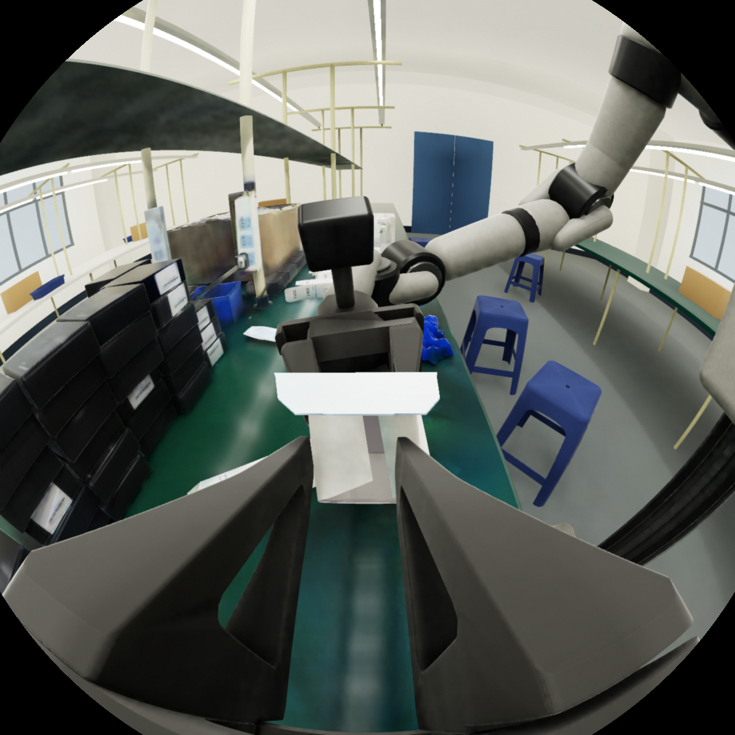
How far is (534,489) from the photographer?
3.459ft

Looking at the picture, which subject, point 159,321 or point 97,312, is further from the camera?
point 159,321

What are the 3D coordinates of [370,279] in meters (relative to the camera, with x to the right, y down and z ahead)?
(0.003, -0.077, 0.253)

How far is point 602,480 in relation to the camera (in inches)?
40.56

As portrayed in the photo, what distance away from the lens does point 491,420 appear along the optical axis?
1.406 m

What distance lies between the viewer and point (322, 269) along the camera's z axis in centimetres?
17.7

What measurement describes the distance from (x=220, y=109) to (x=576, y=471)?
1.763 m

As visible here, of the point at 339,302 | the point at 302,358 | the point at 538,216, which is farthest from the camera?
the point at 538,216

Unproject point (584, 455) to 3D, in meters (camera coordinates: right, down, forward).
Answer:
(1.086, 0.439, 1.166)

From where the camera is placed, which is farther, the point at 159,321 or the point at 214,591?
the point at 159,321

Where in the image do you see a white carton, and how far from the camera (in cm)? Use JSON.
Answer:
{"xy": [398, 401], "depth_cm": 6.6}

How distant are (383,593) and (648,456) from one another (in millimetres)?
1804

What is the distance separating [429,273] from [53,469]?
0.450 m

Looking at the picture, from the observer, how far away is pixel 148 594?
0.052ft

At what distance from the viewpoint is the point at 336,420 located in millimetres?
103

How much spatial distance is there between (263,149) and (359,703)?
1.560 meters

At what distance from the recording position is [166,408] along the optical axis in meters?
0.382

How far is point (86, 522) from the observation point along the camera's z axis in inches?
7.69
